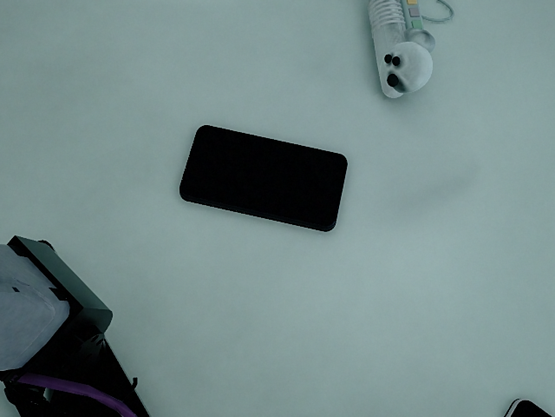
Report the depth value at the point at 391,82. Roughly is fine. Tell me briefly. From the lens, the point at 391,82 is about 24 in away.
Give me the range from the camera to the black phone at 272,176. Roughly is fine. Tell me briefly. From where the picture was taken, the black phone at 272,176 is about 24 in away.
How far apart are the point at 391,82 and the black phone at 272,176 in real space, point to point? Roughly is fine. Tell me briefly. Straight-line distance, the point at 391,82 to the black phone at 272,176: 6 in.
